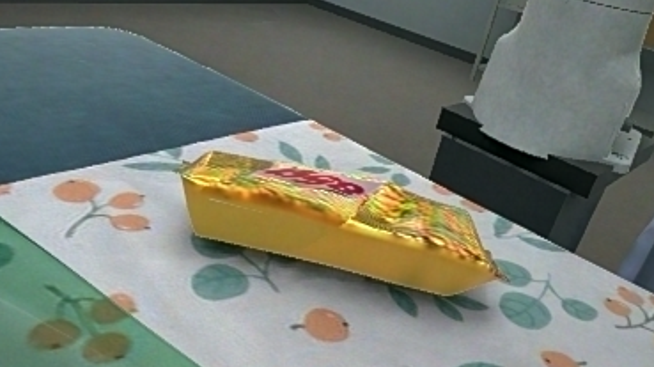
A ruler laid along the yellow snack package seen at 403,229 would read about 169 mm.
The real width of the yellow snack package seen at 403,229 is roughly 57 mm.
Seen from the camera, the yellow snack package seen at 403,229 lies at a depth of 303 mm.
